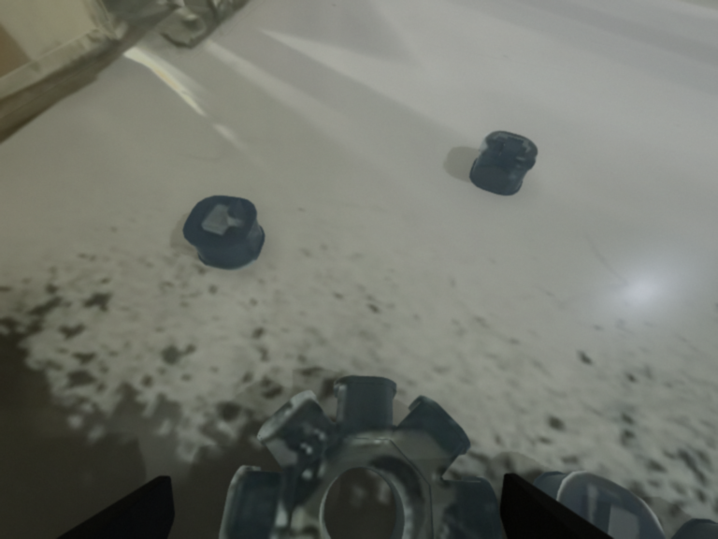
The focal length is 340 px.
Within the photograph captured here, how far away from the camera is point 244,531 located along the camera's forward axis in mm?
93

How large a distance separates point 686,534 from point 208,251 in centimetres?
20.9

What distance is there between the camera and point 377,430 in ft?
0.352

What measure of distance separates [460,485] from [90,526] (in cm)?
9.1

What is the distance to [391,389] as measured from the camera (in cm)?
11.5

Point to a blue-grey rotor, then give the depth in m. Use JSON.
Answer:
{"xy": [361, 429], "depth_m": 0.107}

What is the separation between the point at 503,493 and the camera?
3.65 inches

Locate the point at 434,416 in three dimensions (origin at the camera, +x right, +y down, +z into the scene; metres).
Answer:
(0.025, 0.048, 0.110)

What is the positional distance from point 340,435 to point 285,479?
2.0 centimetres

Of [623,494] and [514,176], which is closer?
[623,494]

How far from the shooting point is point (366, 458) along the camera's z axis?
0.343ft

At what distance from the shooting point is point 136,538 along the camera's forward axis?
75 mm

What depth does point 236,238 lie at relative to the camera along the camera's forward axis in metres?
0.153

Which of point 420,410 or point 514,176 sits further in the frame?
point 514,176

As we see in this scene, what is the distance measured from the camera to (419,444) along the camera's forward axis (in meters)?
0.105

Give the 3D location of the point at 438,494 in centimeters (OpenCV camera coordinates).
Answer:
(2.3, 6.6, 9.8)

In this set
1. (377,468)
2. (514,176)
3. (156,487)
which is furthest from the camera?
(514,176)

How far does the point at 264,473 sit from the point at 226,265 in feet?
0.317
